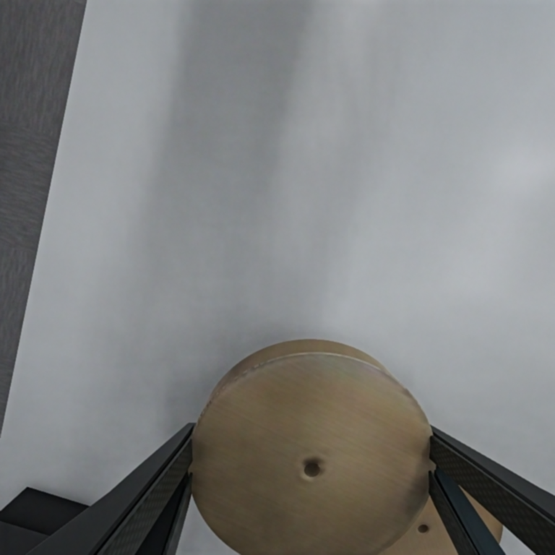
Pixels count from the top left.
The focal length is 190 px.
the light wooden disc seen at (x=267, y=461) or the spot at pixel (x=294, y=185) farther away ... the spot at pixel (x=294, y=185)
the spot at pixel (x=504, y=535) or the spot at pixel (x=10, y=223) farther away ... the spot at pixel (x=10, y=223)
the spot at pixel (x=476, y=181) or the spot at pixel (x=537, y=495) farther away ... the spot at pixel (x=476, y=181)
